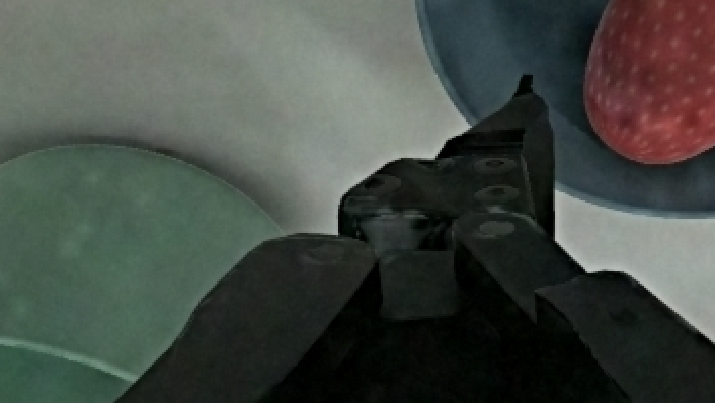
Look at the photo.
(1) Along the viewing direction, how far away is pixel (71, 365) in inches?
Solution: 14.1 inches
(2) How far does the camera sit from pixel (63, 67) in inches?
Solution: 11.1 inches
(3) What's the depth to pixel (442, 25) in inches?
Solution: 7.8 inches
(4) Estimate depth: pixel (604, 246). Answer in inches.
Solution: 11.6 inches
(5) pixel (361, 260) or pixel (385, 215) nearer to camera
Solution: pixel (361, 260)
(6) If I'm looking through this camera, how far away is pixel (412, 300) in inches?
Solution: 4.4 inches
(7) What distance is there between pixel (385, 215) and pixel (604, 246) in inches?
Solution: 7.1 inches
